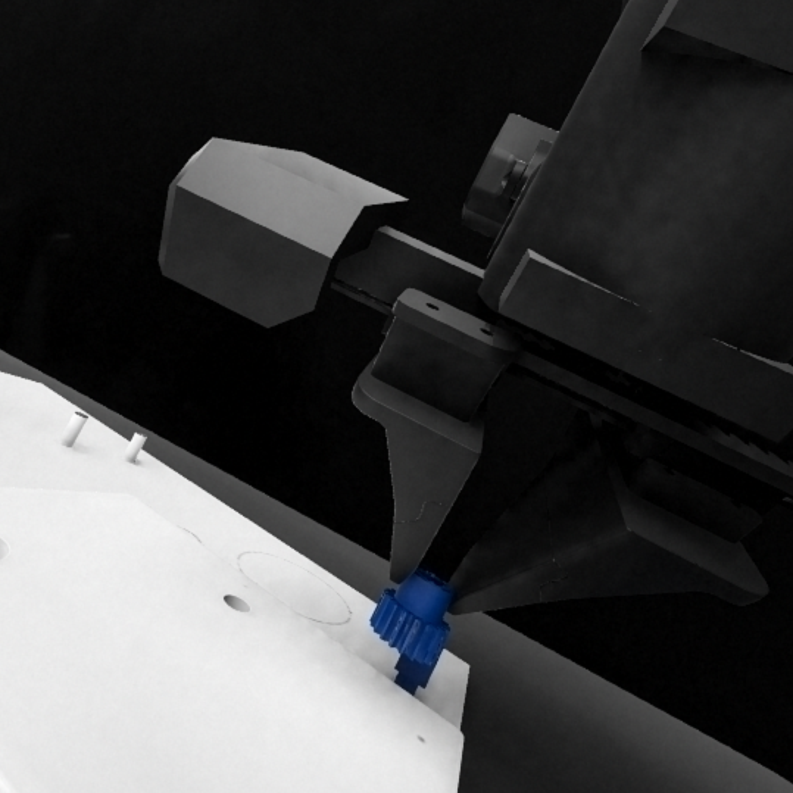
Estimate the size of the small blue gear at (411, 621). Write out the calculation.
Physical size ≈ 2.6 cm
Endpoints: (397, 650), (434, 575)
Apparent size = sqrt((434 - 397)^2 + (650 - 575)^2) = 84 px
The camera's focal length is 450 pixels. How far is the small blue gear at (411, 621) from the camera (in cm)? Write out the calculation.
Distance from the camera = focal length * physical size / apparent size = 450 * 2.6 / 84 = 13.9 cm
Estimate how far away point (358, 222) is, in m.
0.086
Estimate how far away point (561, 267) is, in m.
0.077
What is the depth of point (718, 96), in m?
0.061
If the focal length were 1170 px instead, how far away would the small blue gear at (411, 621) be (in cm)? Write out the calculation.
Distance from the camera = focal length * physical size / apparent size = 1170 * 2.6 / 84 = 36.2 cm
